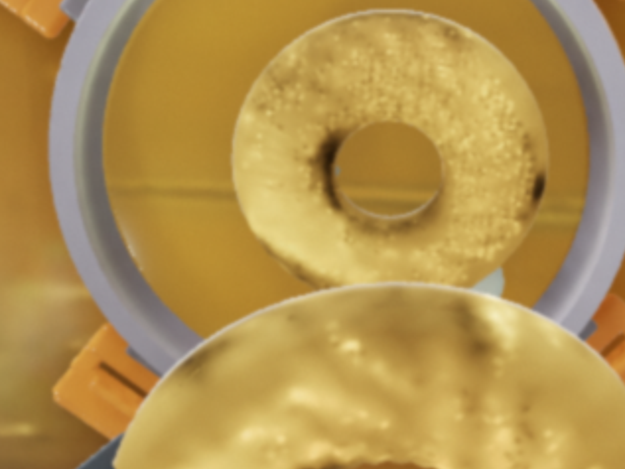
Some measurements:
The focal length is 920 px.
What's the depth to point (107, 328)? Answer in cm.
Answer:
20.8 cm.
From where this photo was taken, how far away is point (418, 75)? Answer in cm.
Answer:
17.1 cm.
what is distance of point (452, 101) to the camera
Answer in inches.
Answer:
6.8 in.
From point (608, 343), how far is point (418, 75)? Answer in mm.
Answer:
77 mm.
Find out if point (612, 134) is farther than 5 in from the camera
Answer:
Yes.
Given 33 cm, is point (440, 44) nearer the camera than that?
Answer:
Yes.
